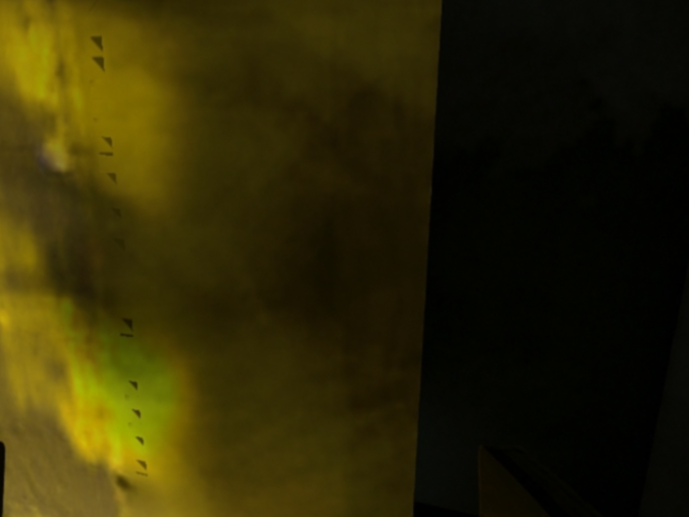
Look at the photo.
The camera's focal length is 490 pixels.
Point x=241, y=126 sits 3.0 in from the gripper's fingertips.
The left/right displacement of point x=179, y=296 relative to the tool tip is 1.0 in to the left.
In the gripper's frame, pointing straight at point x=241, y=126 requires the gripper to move up.
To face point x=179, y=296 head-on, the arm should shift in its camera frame up.
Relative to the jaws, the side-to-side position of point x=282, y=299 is 0.2 in to the right.
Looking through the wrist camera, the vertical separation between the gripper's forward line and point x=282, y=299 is 1.3 in up.
